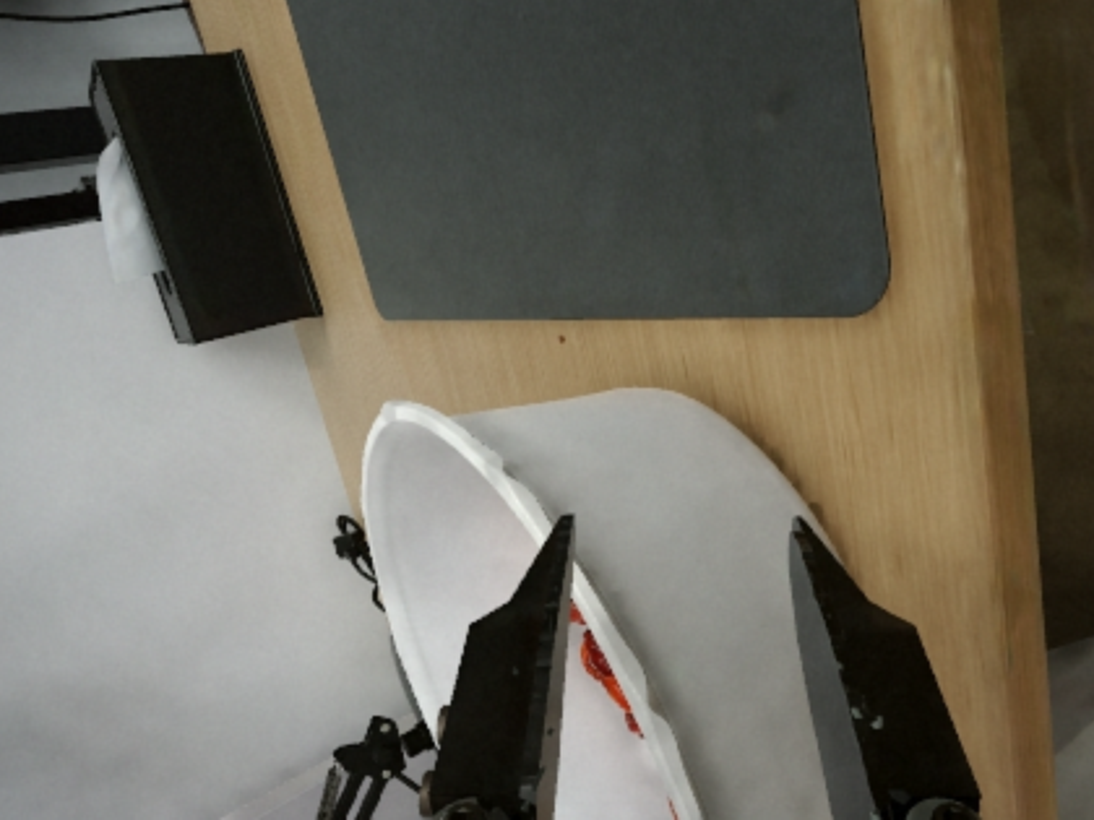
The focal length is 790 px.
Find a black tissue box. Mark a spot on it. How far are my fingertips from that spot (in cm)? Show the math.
Where the fingertips would meet: at (679, 523), depth ≈ 14.7 cm
Black tissue box: at (188, 162), depth ≈ 56.8 cm
Forward = object depth - fingertip depth = 56.8 - 14.7 = 42.1 cm
Right of the fingertips ≈ -33.4 cm
Down from the fingertips ≈ -19.6 cm
Straight-line distance = √(forward² + right² + down²) = √(42.1² + (-33.4)² + (-19.6)²) = 57.2 cm
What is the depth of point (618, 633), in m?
0.186
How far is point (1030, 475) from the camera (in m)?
0.210
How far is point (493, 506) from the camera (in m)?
0.366
